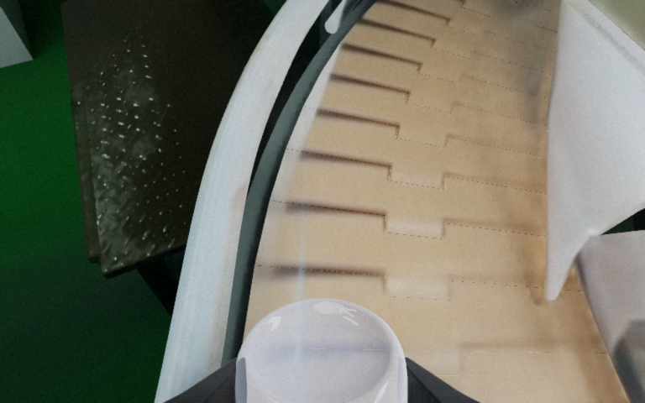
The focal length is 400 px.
Camera distance of the surface at (527, 277)?
The z-distance from the camera to the surface at (527, 277) is 213 millimeters.
Please tell me the depth of the curved guide rail located at (205, 259) as seen from the camera.
From the lens, the curved guide rail located at (205, 259) is about 150 millimeters away.
From where this photo was taken, how far away is the surface at (246, 112)?
Along the camera's viewing axis, the surface at (246, 112) is 200 millimeters out.
Range to the surface at (553, 339)?
The picture puts the surface at (553, 339) at a depth of 194 millimeters.
Does the camera see the surface at (130, 63) at a greater distance than the surface at (383, 20)? Reply YES or NO.
YES
what is distance between the curved guide rail located at (205, 259) and the surface at (130, 63)
The vector from the curved guide rail located at (205, 259) to the surface at (130, 63) has a length of 848 millimeters.
Determine the distance from the surface at (246, 112) to the surface at (383, 20).
The estimated distance from the surface at (383, 20) to the surface at (246, 112) is 220 millimeters.
Where along the depth axis is the surface at (589, 260), counting from the camera?
The camera sees the surface at (589, 260) at a depth of 206 millimeters.
